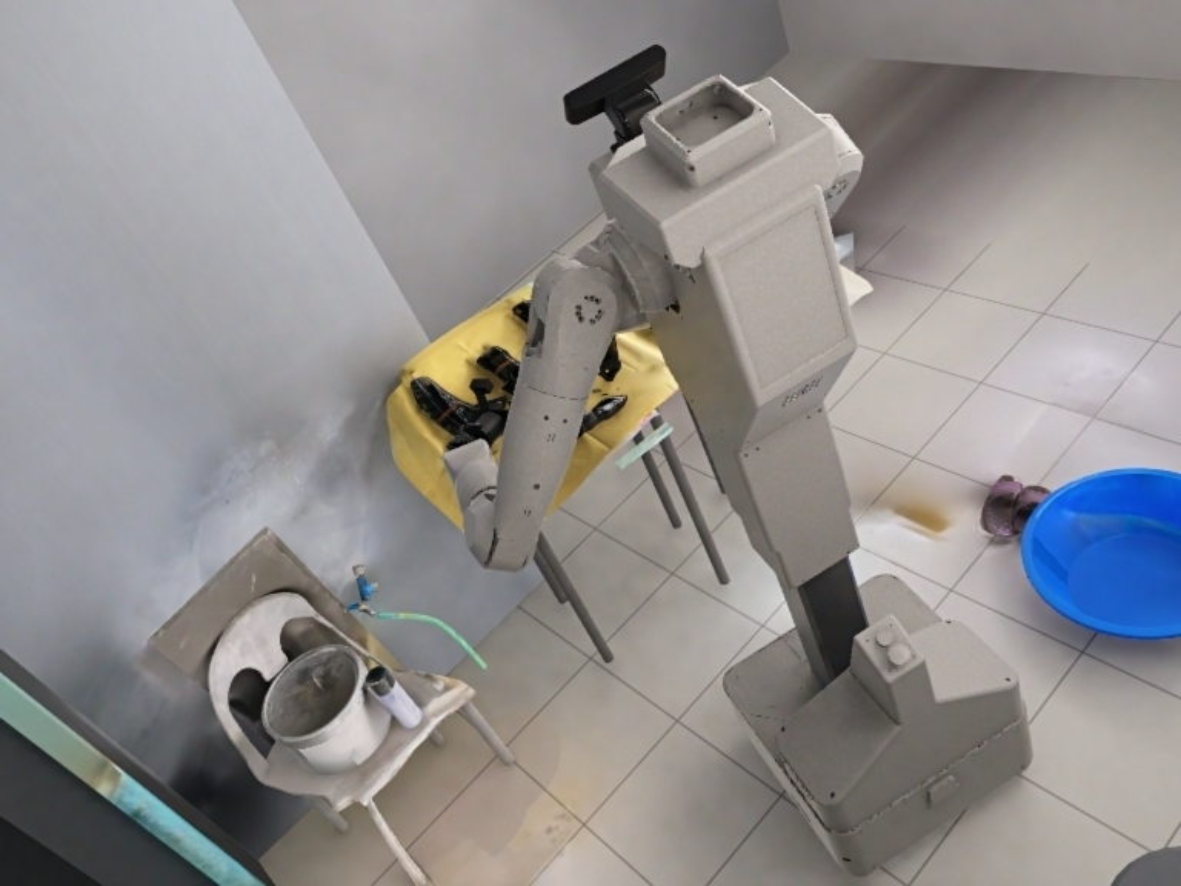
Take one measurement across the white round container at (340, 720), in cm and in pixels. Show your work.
Actual span ≈ 31.1 cm
Opposite edges: (286, 666), (372, 752)
Span in the image = √((372 − 286)² + (752 − 666)²) = 122 px
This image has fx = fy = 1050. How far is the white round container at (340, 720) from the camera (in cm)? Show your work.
Distance from the camera = focal length × actual span ÷ span in the image = 1050 × 31.1 ÷ 122 = 267.7 cm
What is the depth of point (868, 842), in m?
2.157
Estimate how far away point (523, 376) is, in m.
1.592
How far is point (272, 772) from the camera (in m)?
2.620
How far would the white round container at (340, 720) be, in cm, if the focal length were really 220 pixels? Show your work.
Distance from the camera = focal length × actual span ÷ span in the image = 220 × 31.1 ÷ 122 = 56.1 cm
